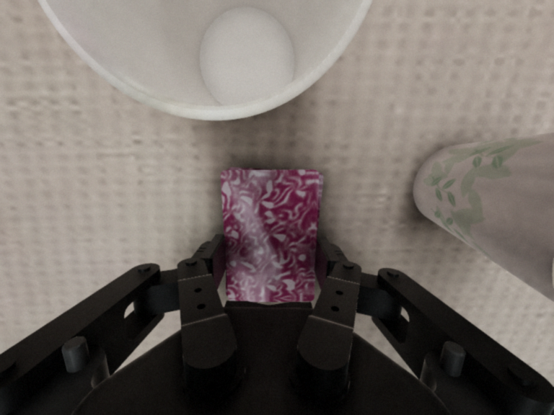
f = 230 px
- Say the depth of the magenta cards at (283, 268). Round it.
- Measured from the camera, the magenta cards at (283, 268) is 6 in away.
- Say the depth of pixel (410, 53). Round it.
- Measured from the camera, pixel (410, 53) is 5 in away.
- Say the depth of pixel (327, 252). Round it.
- Measured from the camera, pixel (327, 252) is 5 in away.
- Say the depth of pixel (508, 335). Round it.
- Measured from the camera, pixel (508, 335) is 7 in away.
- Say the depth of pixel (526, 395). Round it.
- Measured from the camera, pixel (526, 395) is 2 in away.
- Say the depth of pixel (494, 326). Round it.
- Measured from the camera, pixel (494, 326) is 7 in away.
